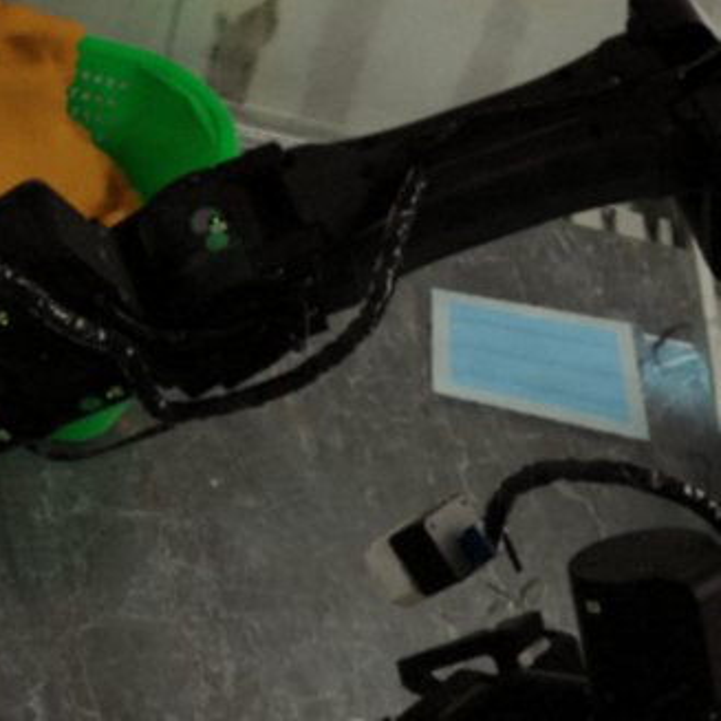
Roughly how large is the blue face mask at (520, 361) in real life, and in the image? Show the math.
Real size ~ 13.1 cm
Edges: (432, 345), (639, 383)
Size in the image = sqrt((639 - 432)**2 + (383 - 345)**2) = 210 px
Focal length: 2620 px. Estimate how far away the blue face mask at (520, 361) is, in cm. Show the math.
Distance from the camera = focal length * real size / size in the image = 2620 * 13.1 / 210 = 163.4 cm
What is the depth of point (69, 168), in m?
1.525
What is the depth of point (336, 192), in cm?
115.6
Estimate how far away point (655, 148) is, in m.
1.152
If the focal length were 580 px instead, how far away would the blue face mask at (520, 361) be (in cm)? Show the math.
Distance from the camera = focal length * real size / size in the image = 580 * 13.1 / 210 = 36.2 cm
